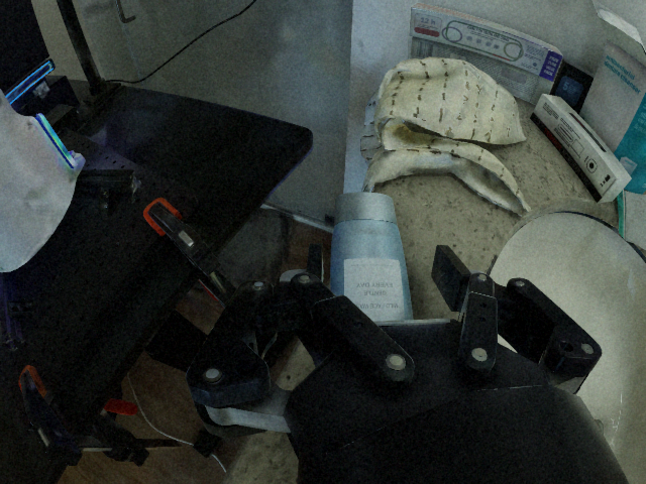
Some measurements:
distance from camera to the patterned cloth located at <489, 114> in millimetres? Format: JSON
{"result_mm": 241}
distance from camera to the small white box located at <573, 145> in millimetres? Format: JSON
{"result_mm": 249}
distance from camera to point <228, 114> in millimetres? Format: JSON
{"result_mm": 378}
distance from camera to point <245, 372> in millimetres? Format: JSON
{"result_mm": 79}
